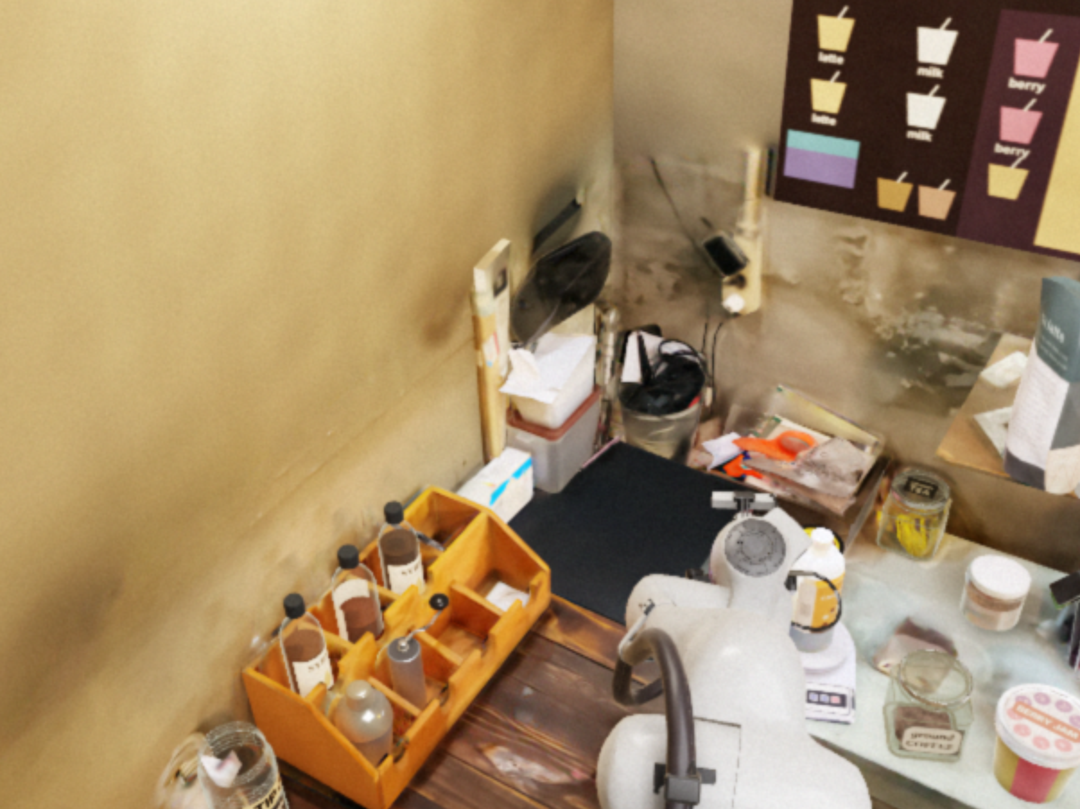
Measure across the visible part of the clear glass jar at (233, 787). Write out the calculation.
Actual span ≈ 10.2 cm
Opposite edges: (204, 795), (279, 775)
Apparent span = √((279 - 204)² + (795 - 775)²) = 78 px
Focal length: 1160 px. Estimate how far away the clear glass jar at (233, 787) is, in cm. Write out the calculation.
Distance = focal length × actual span / apparent span = 1160 × 10.2 / 78 = 151.7 cm
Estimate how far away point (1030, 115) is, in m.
1.689
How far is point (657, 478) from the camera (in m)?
2.156
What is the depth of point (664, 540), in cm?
202.2
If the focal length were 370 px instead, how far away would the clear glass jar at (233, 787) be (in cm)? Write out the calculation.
Distance = focal length × actual span / apparent span = 370 × 10.2 / 78 = 48.4 cm
